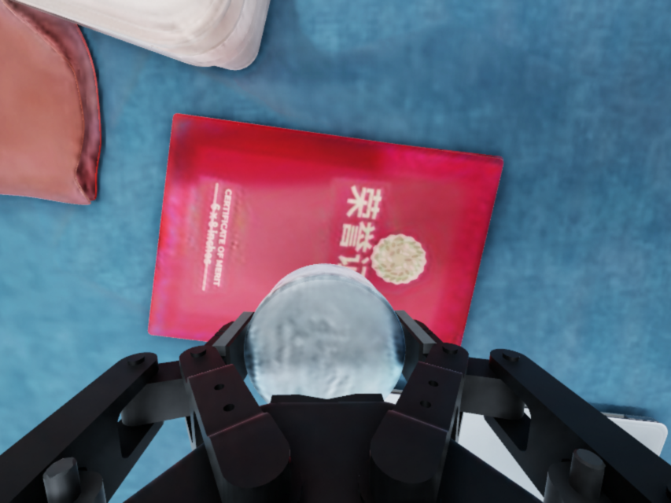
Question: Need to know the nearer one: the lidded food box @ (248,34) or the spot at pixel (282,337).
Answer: the spot at pixel (282,337)

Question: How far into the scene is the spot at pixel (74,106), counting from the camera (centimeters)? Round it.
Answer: 18cm

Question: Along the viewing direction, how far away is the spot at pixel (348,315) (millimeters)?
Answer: 120mm

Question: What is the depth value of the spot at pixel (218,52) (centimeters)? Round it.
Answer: 16cm

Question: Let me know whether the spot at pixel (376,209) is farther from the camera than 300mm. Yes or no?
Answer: no

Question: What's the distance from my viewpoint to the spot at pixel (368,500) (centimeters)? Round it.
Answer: 5cm

